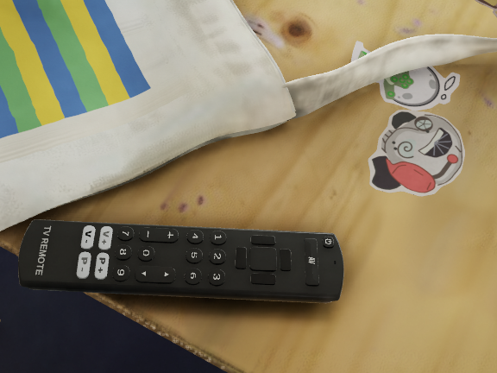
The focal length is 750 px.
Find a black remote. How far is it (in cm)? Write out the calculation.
Location: (101, 256)
Endpoints: (19, 254), (344, 268)
Span in pixels = sqrt((344 - 19)^2 + (268 - 254)^2) = 325 px
Physical span ≈ 15.7 cm
Depth = focal length * physical span / span in pixels = 750 * 15.7 / 325 = 36.2 cm
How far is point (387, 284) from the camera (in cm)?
37.7
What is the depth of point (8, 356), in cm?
88.6
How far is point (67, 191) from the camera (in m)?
0.384
